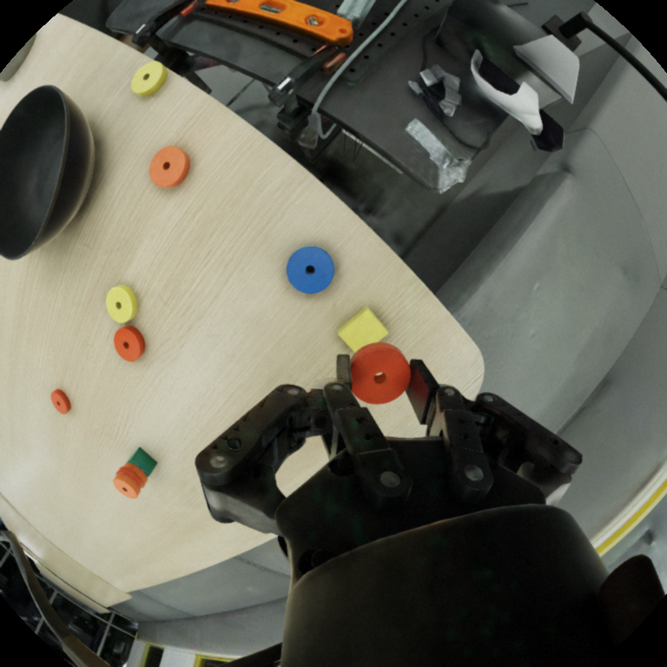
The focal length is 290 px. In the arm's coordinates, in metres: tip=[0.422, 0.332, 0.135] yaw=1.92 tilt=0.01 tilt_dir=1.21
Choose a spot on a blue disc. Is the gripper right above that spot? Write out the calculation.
Blue disc: at (304, 256)
Where the gripper would land: (365, 332)
Error right in the picture ≈ -0.052 m
Error up in the picture ≈ 0.056 m
Picture right, in the arm's axes = (cos(yaw), sin(yaw)) = (cos(1.92), sin(1.92)) = (-0.342, 0.940)
Picture up, in the arm's axes = (-sin(yaw), cos(yaw)) = (-0.940, -0.342)
Move = error right · picture right + error up · picture up = -0.052 · (-0.342, 0.940) + 0.056 · (-0.940, -0.342) = (-0.035, -0.068) m
Goal = tip + move = (0.422, 0.332) + (-0.035, -0.068) = (0.387, 0.264) m
Length of the move = √((-0.035)² + (-0.068)²) = 0.076 m
Lined up (within 0.02 m)? 0.076 ≥ 0.02, so no
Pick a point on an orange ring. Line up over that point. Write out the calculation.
Orange ring: at (161, 175)
Where the gripper would land: (365, 332)
Error right in the picture ≈ -0.177 m
Error up in the picture ≈ 0.125 m
Picture right, in the arm's axes = (cos(yaw), sin(yaw)) = (cos(1.92), sin(1.92)) = (-0.342, 0.940)
Picture up, in the arm's axes = (-sin(yaw), cos(yaw)) = (-0.940, -0.342)
Move = error right · picture right + error up · picture up = -0.177 · (-0.342, 0.940) + 0.125 · (-0.940, -0.342) = (-0.057, -0.209) m
Goal = tip + move = (0.422, 0.332) + (-0.057, -0.209) = (0.365, 0.123) m
Length of the move = √((-0.057)² + (-0.209)²) = 0.217 m
Lined up before moving (within 0.02 m)? 0.217 ≥ 0.02, so no
